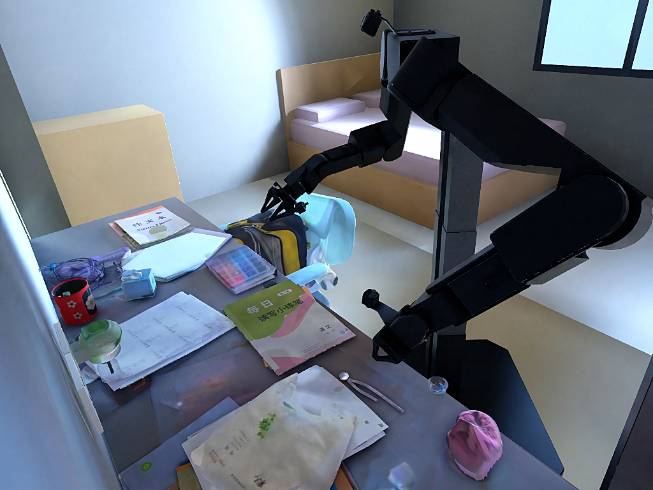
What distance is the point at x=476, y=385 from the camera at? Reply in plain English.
The image puts the point at x=476, y=385 at a depth of 151.2 cm.

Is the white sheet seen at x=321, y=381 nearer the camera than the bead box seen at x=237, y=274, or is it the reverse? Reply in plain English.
From the camera's viewpoint, the closer of the white sheet seen at x=321, y=381 and the bead box seen at x=237, y=274 is the white sheet.

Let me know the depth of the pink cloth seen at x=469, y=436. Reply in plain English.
The pink cloth seen at x=469, y=436 sits 72.2 cm from the camera.

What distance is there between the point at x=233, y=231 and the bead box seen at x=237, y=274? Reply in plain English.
Taking depth into account, the point at x=233, y=231 and the bead box seen at x=237, y=274 are 57.2 cm apart.

